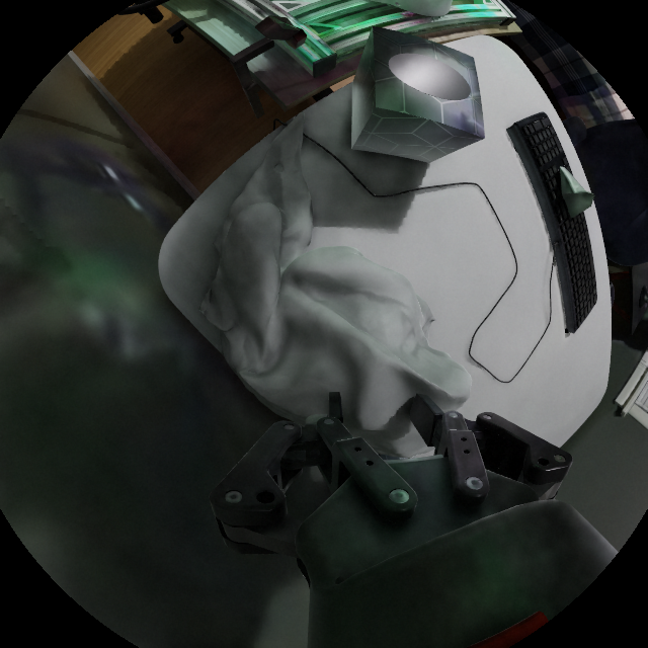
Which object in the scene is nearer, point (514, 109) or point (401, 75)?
point (401, 75)

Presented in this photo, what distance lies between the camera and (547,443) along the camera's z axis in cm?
7.3

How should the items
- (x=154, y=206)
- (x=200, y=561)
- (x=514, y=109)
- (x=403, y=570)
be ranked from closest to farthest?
(x=403, y=570)
(x=200, y=561)
(x=514, y=109)
(x=154, y=206)

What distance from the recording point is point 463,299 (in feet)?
1.184

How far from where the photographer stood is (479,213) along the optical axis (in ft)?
1.032

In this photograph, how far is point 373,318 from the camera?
0.199 meters

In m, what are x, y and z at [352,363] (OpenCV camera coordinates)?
(0.019, 0.027, 0.170)

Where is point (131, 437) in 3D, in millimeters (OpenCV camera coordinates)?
(-179, 106, 175)

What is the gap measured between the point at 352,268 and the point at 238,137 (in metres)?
1.019

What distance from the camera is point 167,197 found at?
61.0cm

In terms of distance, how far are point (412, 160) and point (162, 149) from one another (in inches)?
43.98

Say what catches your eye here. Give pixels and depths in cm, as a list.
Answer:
- tissue [577, 198]: 25.6 cm
- crumpled towel [276, 289]: 24.2 cm
- black keyboard [547, 150]: 25.6 cm

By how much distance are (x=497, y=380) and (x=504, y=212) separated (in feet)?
1.037

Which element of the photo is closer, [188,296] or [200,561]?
[200,561]

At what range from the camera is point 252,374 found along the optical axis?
268mm

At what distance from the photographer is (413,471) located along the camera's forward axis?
7.8 centimetres

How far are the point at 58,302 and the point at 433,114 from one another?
0.416 meters

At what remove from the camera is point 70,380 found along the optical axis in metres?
0.147
